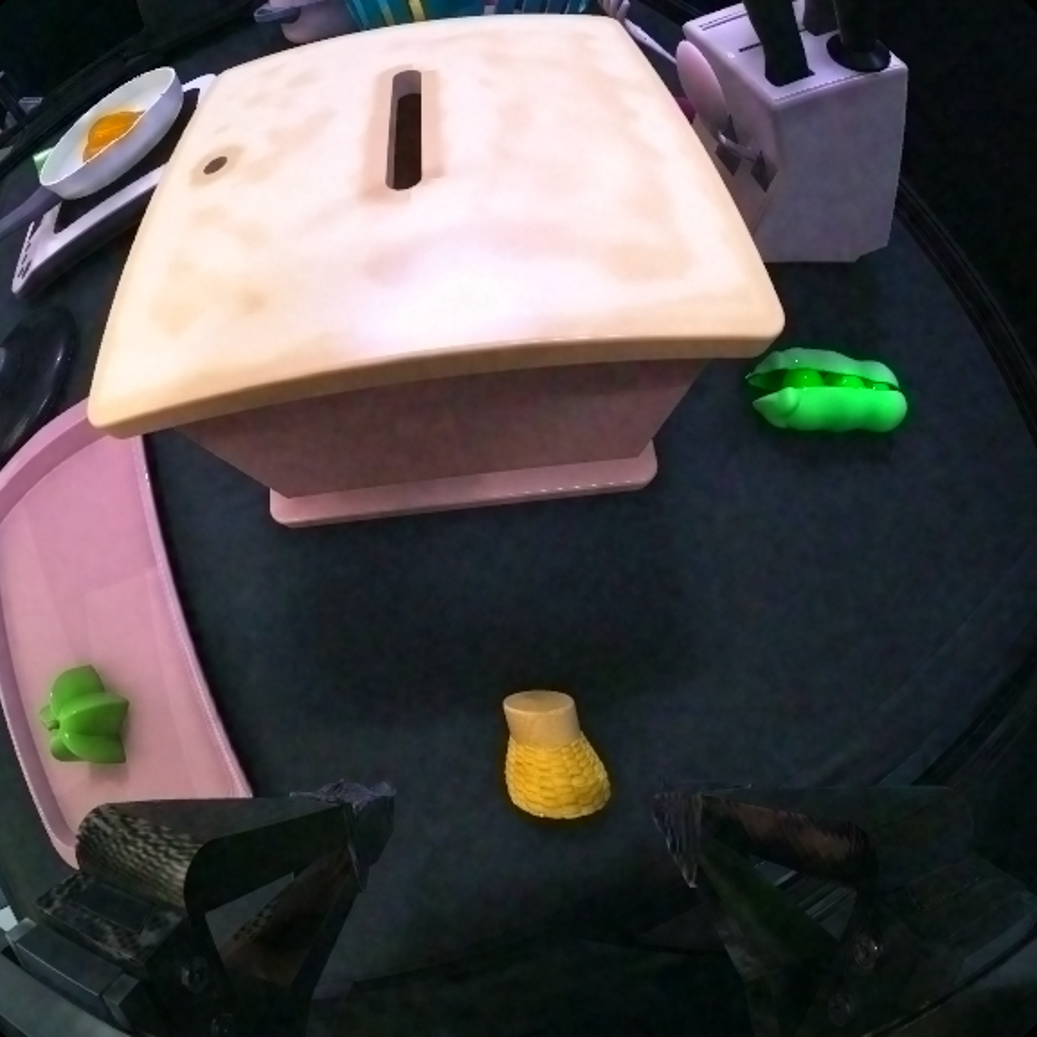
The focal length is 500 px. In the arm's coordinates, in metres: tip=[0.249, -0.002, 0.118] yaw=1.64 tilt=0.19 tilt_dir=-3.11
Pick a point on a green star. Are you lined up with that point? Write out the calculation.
Green star: pixel (81, 712)
Where the gripper would land: (521, 769)
Offset right in the picture ≈ -0.179 m
Offset up in the picture ≈ -0.003 m
Picture right, in the arm's axes = (cos(yaw), sin(yaw)) = (cos(1.64), sin(1.64)) = (-0.069, 0.998)
Picture up, in the arm's axes = (-sin(yaw), cos(yaw)) = (-0.998, -0.069)
Move = offset right · picture right + offset up · picture up = -0.179 · (-0.069, 0.998) + (-0.003) · (-0.998, -0.069) = (0.015, -0.178) m
Goal = tip + move = (0.249, -0.002) + (0.015, -0.178) = (0.264, -0.180) m
Distance to move = √(0.015² + (-0.178)²) = 0.179 m
Lined up (within 0.02 m)? 0.179 ≥ 0.02, so no
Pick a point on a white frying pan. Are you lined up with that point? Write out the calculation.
White frying pan: pixel (132, 146)
Where the gripper would land: (521, 769)
Offset right in the picture ≈ -0.227 m
Offset up in the picture ≈ 0.294 m
Picture right, in the arm's axes = (cos(yaw), sin(yaw)) = (cos(1.64), sin(1.64)) = (-0.069, 0.998)
Picture up, in the arm's axes = (-sin(yaw), cos(yaw)) = (-0.998, -0.069)
Move = offset right · picture right + offset up · picture up = -0.227 · (-0.069, 0.998) + 0.294 · (-0.998, -0.069) = (-0.278, -0.247) m
Goal = tip + move = (0.249, -0.002) + (-0.278, -0.247) = (-0.029, -0.249) m
Distance to move = √((-0.278)² + (-0.247)²) = 0.372 m
Lined up (within 0.02 m)? 0.372 ≥ 0.02, so no
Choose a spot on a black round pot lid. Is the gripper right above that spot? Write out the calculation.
Black round pot lid: pixel (20, 373)
Where the gripper would land: (521, 769)
Offset right in the picture ≈ -0.301 m
Offset up in the picture ≈ 0.170 m
Picture right, in the arm's axes = (cos(yaw), sin(yaw)) = (cos(1.64), sin(1.64)) = (-0.069, 0.998)
Picture up, in the arm's axes = (-sin(yaw), cos(yaw)) = (-0.998, -0.069)
Move = offset right · picture right + offset up · picture up = -0.301 · (-0.069, 0.998) + 0.170 · (-0.998, -0.069) = (-0.149, -0.312) m
Goal = tip + move = (0.249, -0.002) + (-0.149, -0.312) = (0.100, -0.314) m
Distance to move = √((-0.149)² + (-0.312)²) = 0.346 m
Lined up (within 0.02 m)? 0.346 ≥ 0.02, so no
